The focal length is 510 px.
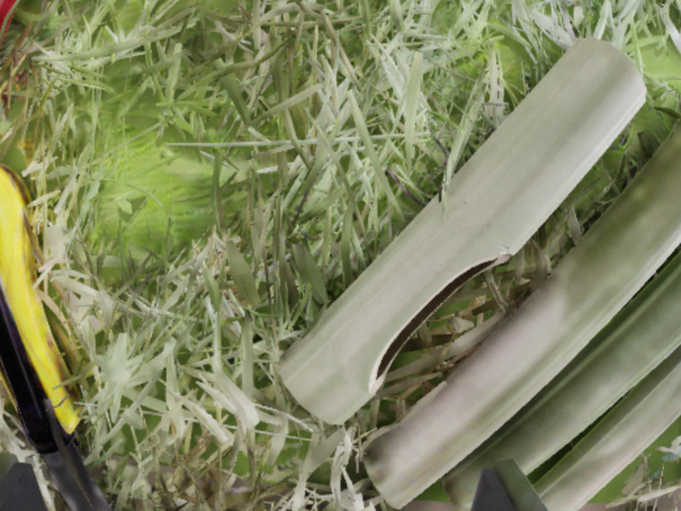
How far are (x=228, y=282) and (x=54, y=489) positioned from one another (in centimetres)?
15.6

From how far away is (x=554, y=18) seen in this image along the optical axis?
6.71 inches

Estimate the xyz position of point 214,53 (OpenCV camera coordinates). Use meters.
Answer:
(-0.043, -0.072, 0.166)

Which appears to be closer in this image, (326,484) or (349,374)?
(349,374)

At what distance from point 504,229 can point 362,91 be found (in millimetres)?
68

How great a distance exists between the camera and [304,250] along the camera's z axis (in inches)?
6.70

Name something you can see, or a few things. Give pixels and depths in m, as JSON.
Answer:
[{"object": "pale green bamboo tube", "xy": [329, 384], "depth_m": 0.167}]

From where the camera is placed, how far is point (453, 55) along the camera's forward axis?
0.176 meters

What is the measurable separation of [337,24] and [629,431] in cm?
21.9

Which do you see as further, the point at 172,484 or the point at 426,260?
the point at 172,484

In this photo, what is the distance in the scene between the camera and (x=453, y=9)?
17.3cm

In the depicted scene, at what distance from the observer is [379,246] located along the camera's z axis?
0.189m

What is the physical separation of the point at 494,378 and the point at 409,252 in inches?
2.47

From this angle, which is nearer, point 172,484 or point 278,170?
point 278,170

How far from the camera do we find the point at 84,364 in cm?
19.1

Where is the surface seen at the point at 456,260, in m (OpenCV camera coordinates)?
(0.037, 0.001, 0.161)

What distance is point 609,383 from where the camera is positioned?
0.189 meters

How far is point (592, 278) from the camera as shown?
0.177 metres
